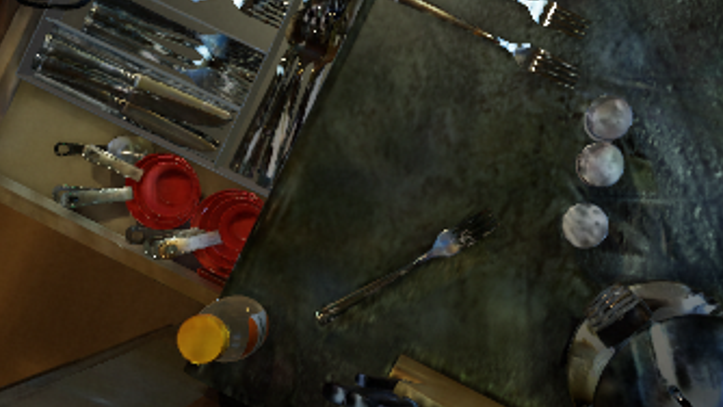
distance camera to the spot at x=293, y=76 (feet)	5.2
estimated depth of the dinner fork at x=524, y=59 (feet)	4.7
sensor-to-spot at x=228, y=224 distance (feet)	5.3
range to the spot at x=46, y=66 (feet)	5.3
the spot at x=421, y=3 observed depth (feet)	4.7
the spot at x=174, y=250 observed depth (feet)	5.2
